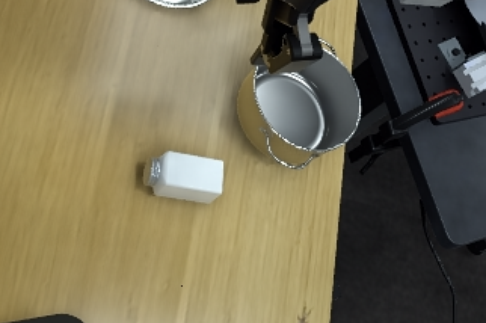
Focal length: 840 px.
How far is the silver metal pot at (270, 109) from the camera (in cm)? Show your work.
Actual size ~ 12.7 cm
Edges: (247, 135), (351, 75)
Size in pixels = sqrt((351 - 247)**2 + (135 - 75)**2) = 120 px
Distance = focal length * actual size / size in pixels = 840 * 12.7 / 120 = 88.9 cm
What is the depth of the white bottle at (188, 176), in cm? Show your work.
Actual size ~ 5.7 cm
Edges: (160, 172), (221, 182)
Size in pixels = sqrt((221 - 160)**2 + (182 - 172)**2) = 62 px
Distance = focal length * actual size / size in pixels = 840 * 5.7 / 62 = 77.2 cm
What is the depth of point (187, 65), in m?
0.847
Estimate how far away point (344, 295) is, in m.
1.794
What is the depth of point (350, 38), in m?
0.969
